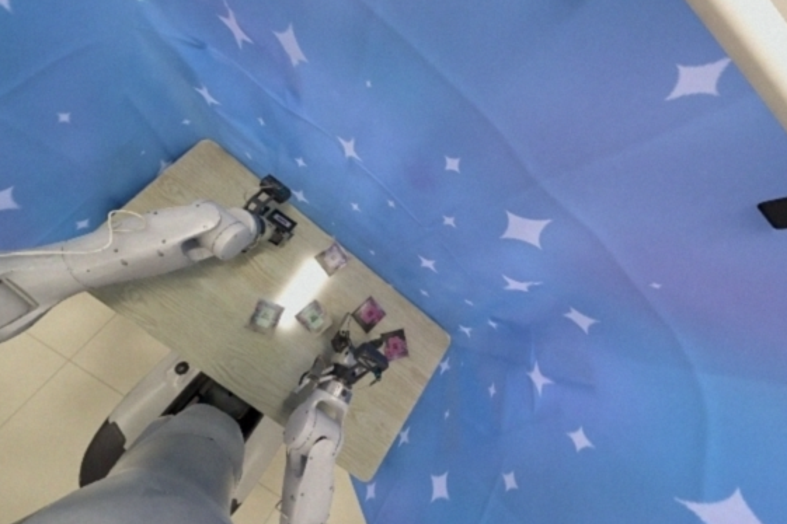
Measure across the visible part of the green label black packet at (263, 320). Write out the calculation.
True span: about 9.1 cm
Opposite edges: (258, 332), (272, 301)
Apparent span = sqrt((272 - 258)^2 + (332 - 301)^2) = 34 px
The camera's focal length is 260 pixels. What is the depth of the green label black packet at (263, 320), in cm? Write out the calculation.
Distance = focal length * true span / apparent span = 260 * 9.1 / 34 = 69.6 cm
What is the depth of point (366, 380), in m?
0.785
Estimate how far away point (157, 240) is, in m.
0.403
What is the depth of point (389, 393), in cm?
79.8
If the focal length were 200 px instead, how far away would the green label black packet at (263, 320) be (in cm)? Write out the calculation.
Distance = focal length * true span / apparent span = 200 * 9.1 / 34 = 53.5 cm
